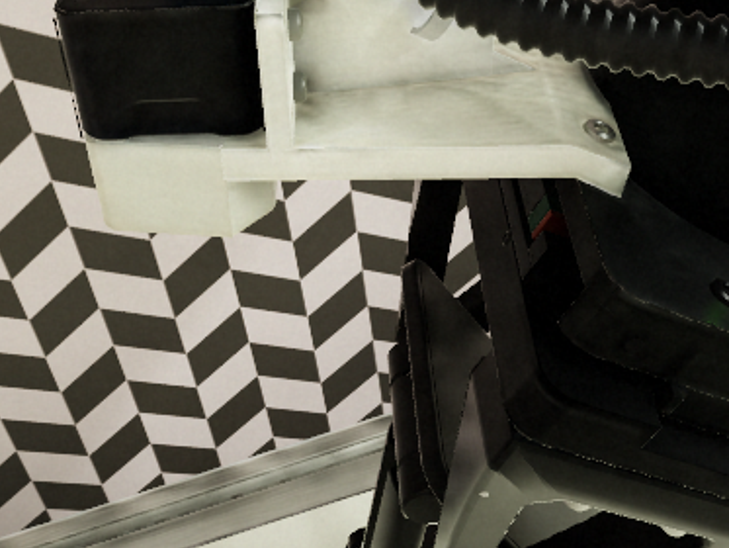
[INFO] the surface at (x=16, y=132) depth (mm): 348
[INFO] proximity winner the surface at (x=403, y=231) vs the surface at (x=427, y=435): surface at (x=427, y=435)
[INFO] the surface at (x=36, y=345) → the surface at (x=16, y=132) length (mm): 93
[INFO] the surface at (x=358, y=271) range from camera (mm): 434
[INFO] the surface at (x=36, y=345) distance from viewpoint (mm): 407
